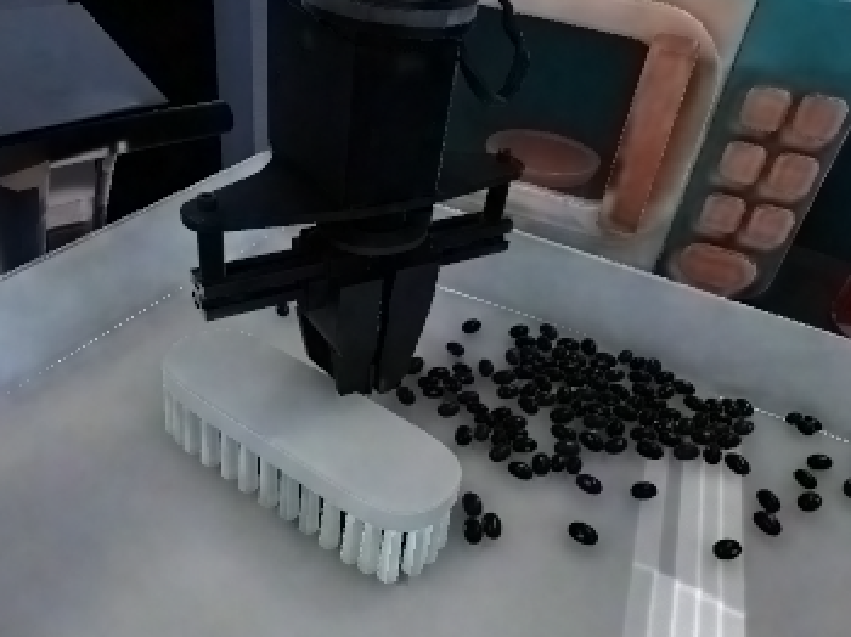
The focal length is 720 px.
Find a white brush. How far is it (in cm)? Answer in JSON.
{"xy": [268, 419], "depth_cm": 20.5}
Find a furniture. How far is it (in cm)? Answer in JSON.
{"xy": [20, 195], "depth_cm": 69.2}
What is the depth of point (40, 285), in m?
0.25
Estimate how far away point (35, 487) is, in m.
0.21
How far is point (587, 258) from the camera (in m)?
0.29
